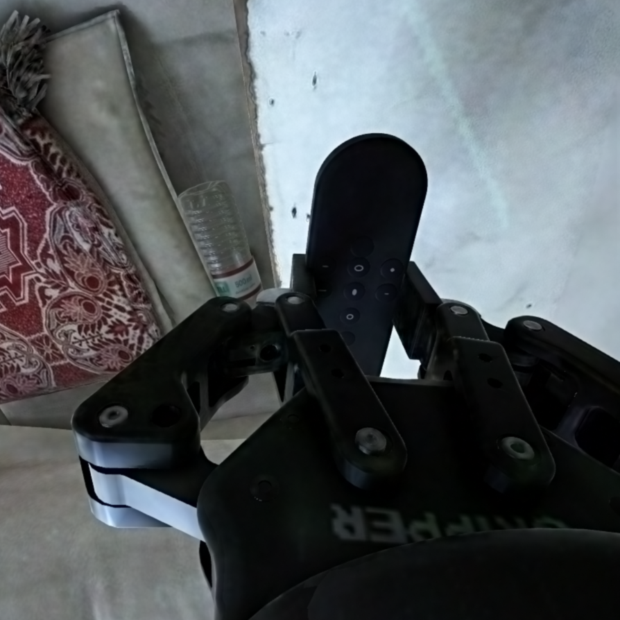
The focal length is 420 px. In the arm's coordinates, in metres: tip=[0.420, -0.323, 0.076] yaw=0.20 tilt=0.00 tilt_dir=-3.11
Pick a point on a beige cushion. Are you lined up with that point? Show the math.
Beige cushion: at (96, 110)
Spot straight below the gripper: (330, 225)
Gap right in the image: about -0.207 m
Gap up in the image: about 0.031 m
Image right, in the arm's axes = (cos(yaw), sin(yaw)) = (cos(0.20), sin(0.20)) = (0.980, 0.199)
Image up, in the arm's axes = (-sin(yaw), cos(yaw)) = (-0.199, 0.980)
Move = gap right * image right + gap up * image up = -0.207 * (0.980, 0.199) + 0.031 * (-0.199, 0.980) = (-0.209, -0.011) m
Goal = tip + move = (0.420, -0.323) + (-0.209, -0.011) = (0.211, -0.334) m
Distance to move = sqrt((-0.209)^2 + (-0.011)^2) = 0.209 m
Lined up (within 0.02 m)? 0.209 >= 0.02, so no
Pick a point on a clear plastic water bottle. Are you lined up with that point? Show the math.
Clear plastic water bottle: at (236, 281)
Spot straight below the gripper: (330, 225)
Gap right in the image: about -0.072 m
Gap up in the image: about -0.149 m
Image right, in the arm's axes = (cos(yaw), sin(yaw)) = (cos(0.20), sin(0.20)) = (0.980, 0.199)
Image up, in the arm's axes = (-sin(yaw), cos(yaw)) = (-0.199, 0.980)
Move = gap right * image right + gap up * image up = -0.072 * (0.980, 0.199) + (-0.149) * (-0.199, 0.980) = (-0.041, -0.160) m
Goal = tip + move = (0.420, -0.323) + (-0.041, -0.160) = (0.379, -0.483) m
Distance to move = sqrt((-0.041)^2 + (-0.160)^2) = 0.165 m
Lined up (within 0.02 m)? 0.165 >= 0.02, so no
